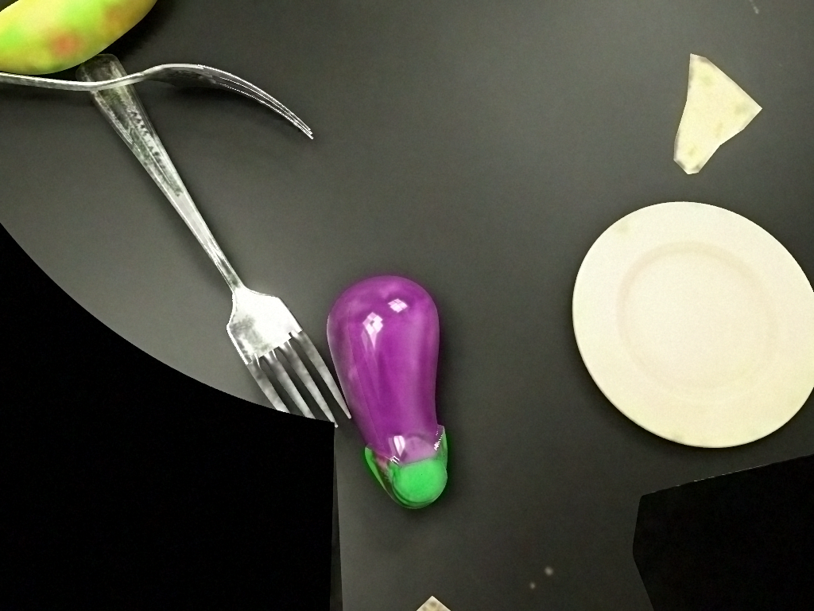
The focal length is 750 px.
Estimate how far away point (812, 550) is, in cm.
7.0
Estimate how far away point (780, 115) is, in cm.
31.8
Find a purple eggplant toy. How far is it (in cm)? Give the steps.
Position in the image: (385, 350)
Edge pixels: (379, 276), (394, 501)
Apparent span = sqrt((394 - 379)^2 + (501 - 276)^2) = 225 px
Physical span ≈ 7.5 cm
Depth = focal length * physical span / apparent span = 750 * 7.5 / 225 = 25.0 cm
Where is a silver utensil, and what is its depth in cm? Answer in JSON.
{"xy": [203, 73], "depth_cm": 29.4}
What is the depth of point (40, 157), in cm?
29.6
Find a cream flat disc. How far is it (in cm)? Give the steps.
Position in the image: (710, 352)
Edge pixels: (693, 202), (693, 446)
Apparent span = 446 - 202 = 244 px
Physical span ≈ 9.6 cm
Depth = focal length * physical span / apparent span = 750 * 9.6 / 244 = 29.5 cm
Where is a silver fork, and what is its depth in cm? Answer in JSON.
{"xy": [261, 333], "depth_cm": 28.0}
